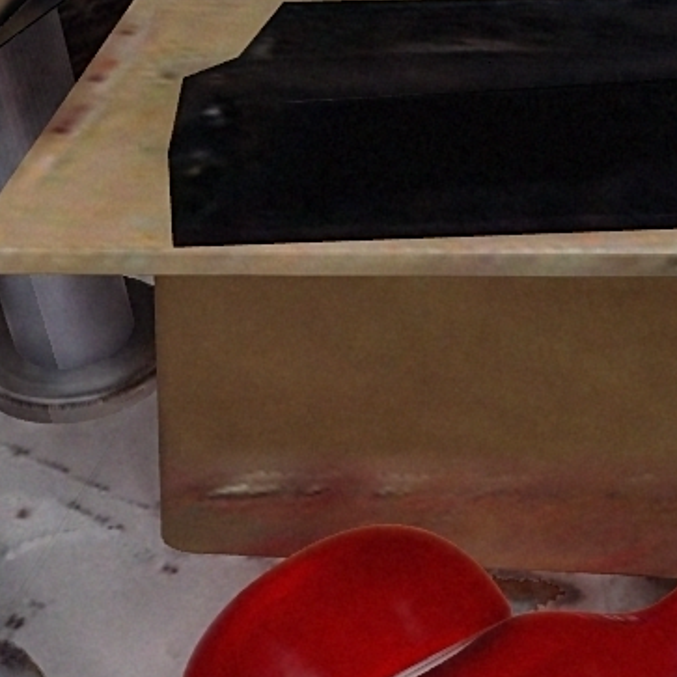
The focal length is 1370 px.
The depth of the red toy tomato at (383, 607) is nineteen centimetres.
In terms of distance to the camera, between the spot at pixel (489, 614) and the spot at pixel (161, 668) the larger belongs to the spot at pixel (161, 668).
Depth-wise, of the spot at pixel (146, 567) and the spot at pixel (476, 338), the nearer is the spot at pixel (476, 338).
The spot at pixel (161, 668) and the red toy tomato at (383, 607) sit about six centimetres from each other.
